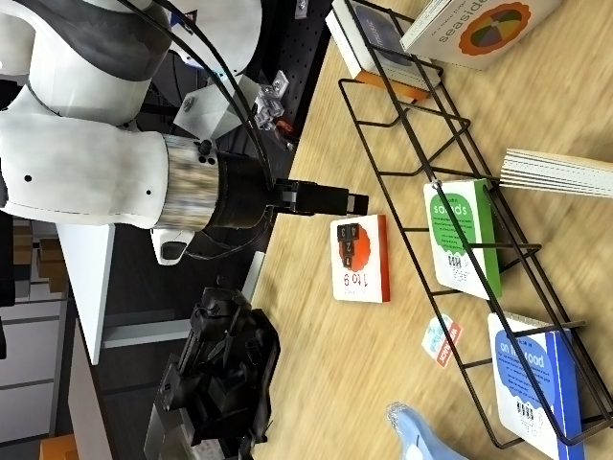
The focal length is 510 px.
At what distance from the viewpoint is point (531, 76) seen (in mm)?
433

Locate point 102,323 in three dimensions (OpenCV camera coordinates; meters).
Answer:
(-0.865, 0.395, 2.164)

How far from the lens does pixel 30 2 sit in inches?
14.61

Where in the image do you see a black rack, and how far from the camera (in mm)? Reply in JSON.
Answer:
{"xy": [574, 440], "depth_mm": 304}

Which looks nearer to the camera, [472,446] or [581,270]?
[581,270]

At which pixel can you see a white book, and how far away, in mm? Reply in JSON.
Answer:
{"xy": [353, 251], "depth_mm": 612}

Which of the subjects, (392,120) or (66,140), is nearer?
(66,140)

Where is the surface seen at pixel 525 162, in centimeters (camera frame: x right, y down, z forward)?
(14.0, -4.3, 32.6)

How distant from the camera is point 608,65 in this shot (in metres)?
0.381

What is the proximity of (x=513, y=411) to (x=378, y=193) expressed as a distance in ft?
0.894

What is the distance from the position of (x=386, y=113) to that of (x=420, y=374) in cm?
29.0

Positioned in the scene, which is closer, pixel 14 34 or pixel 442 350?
pixel 442 350

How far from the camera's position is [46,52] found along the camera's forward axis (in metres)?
0.402

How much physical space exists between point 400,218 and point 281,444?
1.421 feet

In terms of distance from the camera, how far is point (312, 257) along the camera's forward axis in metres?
0.711

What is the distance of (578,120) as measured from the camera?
0.400 meters

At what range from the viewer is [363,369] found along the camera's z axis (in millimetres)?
621

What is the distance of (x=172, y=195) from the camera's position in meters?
0.434

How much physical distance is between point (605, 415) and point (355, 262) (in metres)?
0.317
